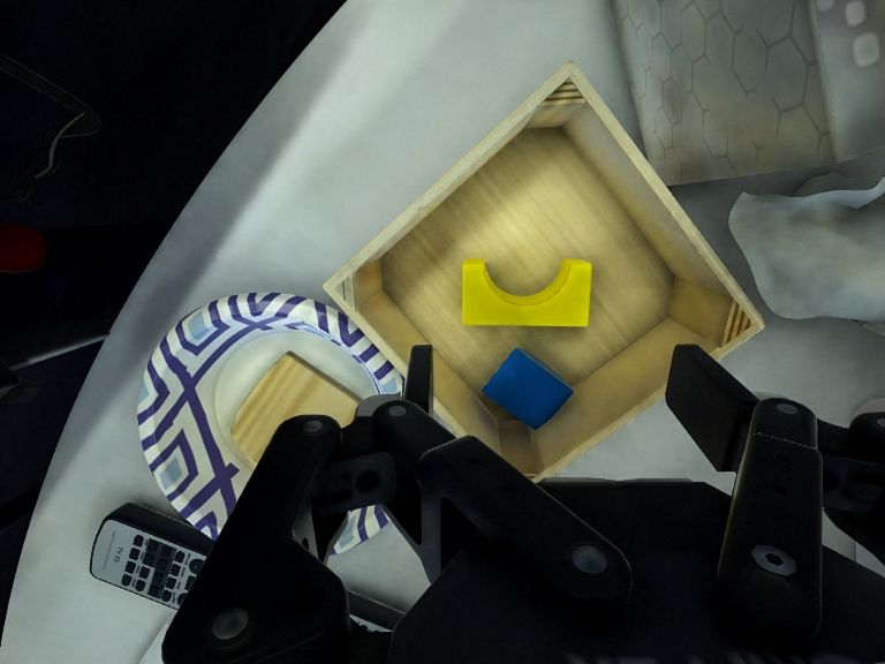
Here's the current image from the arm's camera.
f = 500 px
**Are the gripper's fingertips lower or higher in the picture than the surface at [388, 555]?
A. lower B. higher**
B.

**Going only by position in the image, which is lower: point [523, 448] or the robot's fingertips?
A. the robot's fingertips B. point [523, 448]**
B.

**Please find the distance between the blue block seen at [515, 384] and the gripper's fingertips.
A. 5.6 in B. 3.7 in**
B.

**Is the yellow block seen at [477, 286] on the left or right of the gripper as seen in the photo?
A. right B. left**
B.

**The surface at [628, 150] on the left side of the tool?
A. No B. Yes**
A.

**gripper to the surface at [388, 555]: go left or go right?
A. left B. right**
A.

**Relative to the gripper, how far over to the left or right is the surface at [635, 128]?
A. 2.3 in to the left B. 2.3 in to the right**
B.

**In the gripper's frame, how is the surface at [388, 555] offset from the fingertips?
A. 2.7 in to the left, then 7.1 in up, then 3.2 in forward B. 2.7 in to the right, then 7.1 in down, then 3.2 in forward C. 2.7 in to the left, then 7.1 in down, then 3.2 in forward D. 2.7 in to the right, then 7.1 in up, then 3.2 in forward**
C.

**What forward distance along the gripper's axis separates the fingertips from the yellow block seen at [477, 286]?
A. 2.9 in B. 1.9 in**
A.

